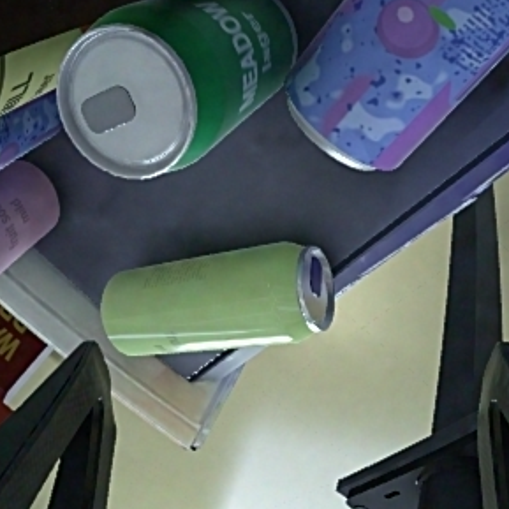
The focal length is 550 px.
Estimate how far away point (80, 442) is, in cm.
10.7
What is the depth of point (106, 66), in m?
0.173
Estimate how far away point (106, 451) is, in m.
0.110
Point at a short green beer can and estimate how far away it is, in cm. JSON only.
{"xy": [185, 69], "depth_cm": 16.6}
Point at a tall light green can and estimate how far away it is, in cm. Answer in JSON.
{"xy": [275, 310], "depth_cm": 28.9}
